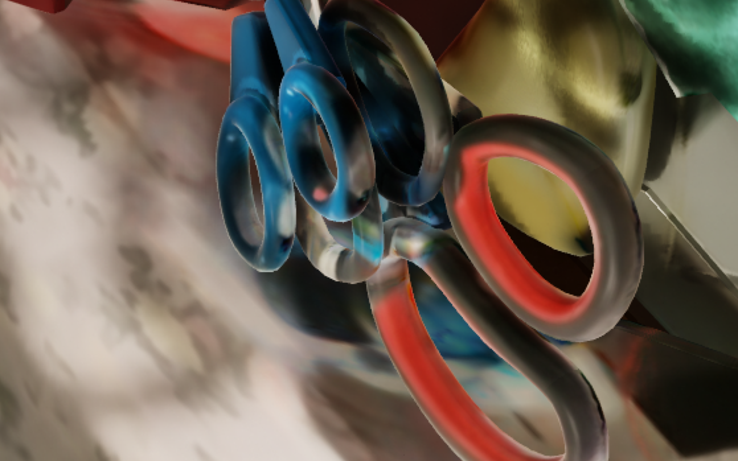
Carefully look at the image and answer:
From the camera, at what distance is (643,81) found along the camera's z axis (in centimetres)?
87.5

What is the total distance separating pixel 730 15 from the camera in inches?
32.23

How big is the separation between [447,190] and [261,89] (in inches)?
1.94

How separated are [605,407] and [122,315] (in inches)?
4.79

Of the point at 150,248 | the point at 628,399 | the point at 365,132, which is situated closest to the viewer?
the point at 365,132

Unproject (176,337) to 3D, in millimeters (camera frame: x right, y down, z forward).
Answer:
(-42, 23, 843)

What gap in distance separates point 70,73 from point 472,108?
0.099 metres

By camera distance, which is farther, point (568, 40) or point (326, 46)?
point (568, 40)

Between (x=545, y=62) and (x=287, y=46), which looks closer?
(x=287, y=46)

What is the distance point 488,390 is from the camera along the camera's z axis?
2.934ft

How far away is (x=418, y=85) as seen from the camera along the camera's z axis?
2.597 feet

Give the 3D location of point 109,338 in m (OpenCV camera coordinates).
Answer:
(-0.057, 0.024, 0.855)

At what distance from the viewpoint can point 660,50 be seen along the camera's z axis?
33.40 inches

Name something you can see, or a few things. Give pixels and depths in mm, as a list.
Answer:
- blue scissors (275, 118): 816 mm

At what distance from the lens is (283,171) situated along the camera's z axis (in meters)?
0.811

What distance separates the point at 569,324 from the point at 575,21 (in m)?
0.105

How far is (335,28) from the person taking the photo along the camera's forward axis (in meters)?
0.815

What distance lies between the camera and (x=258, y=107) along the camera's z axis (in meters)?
0.817
